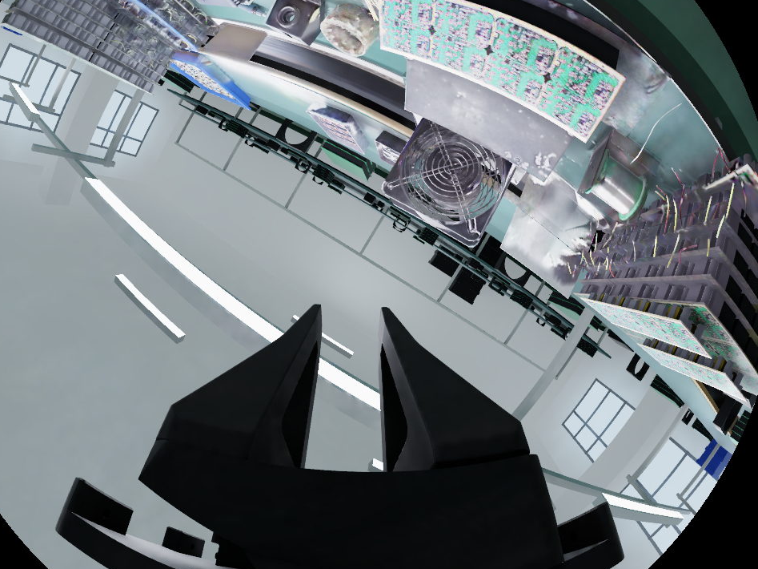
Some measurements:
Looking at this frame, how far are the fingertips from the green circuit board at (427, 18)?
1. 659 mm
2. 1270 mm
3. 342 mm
3
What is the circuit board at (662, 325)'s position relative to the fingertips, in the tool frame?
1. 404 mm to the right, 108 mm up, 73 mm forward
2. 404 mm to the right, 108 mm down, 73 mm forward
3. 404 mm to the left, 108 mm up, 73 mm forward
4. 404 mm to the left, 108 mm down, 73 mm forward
2
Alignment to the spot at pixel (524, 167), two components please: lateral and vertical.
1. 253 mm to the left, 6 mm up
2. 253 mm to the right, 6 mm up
2
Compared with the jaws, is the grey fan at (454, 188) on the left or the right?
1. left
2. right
2
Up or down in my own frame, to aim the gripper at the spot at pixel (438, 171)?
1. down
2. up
1
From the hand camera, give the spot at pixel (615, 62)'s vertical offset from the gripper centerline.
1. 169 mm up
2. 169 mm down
1
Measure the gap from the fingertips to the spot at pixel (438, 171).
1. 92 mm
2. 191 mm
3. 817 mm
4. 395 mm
4
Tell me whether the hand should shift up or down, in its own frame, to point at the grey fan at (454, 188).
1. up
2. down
2
